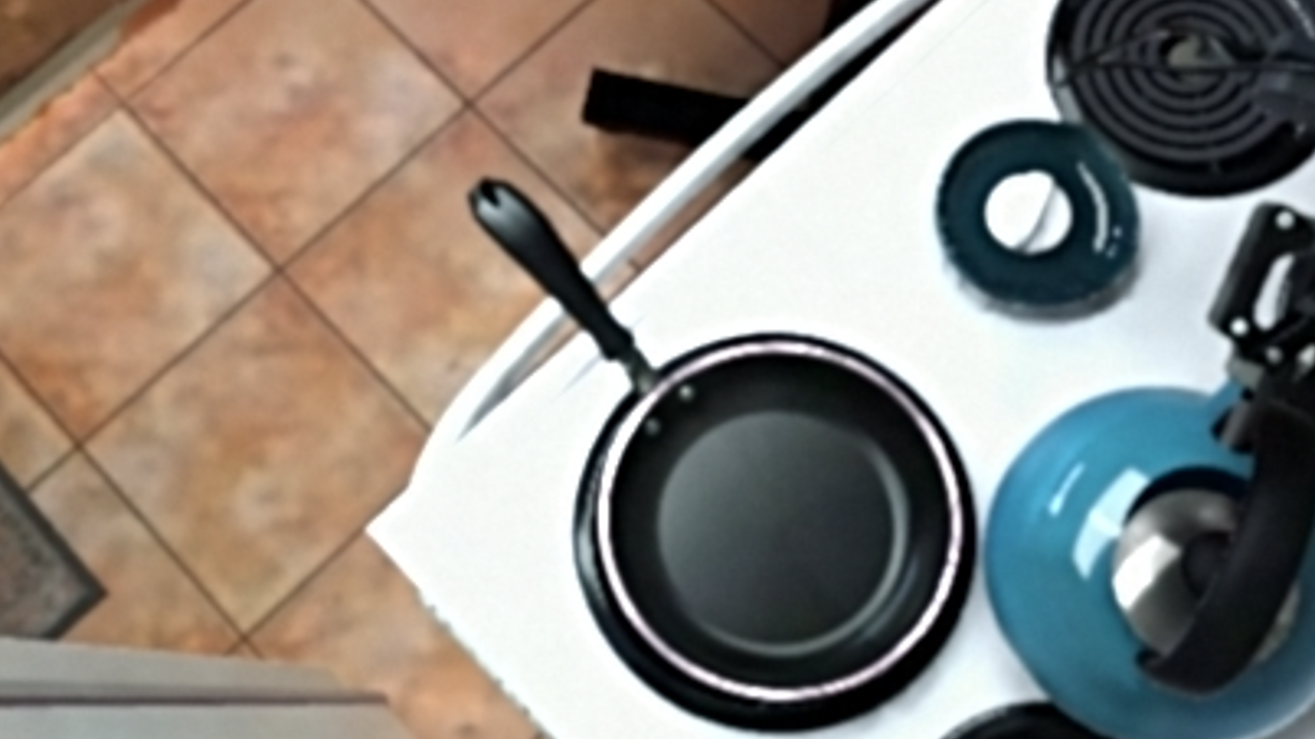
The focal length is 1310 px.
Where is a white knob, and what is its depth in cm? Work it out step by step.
Position in the image: (1015, 220)
Edges: (988, 222), (1069, 206)
Size in the image = sqrt((1069 - 988)^2 + (222 - 206)^2) = 83 px
Physical size: about 5.2 cm
Depth = focal length * physical size / size in the image = 1310 * 5.2 / 83 = 82.1 cm
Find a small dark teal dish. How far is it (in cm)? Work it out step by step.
Position in the image: (1087, 184)
Edges: (933, 212), (1141, 212)
Size in the image = 1141 - 933 = 208 px
Physical size: about 12.9 cm
Depth = focal length * physical size / size in the image = 1310 * 12.9 / 208 = 81.2 cm
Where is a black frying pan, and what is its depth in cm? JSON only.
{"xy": [819, 567], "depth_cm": 78.3}
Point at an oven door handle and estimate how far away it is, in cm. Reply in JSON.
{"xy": [848, 44], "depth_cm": 95.6}
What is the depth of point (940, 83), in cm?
86.9
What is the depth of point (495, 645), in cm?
78.8
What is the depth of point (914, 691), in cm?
77.7
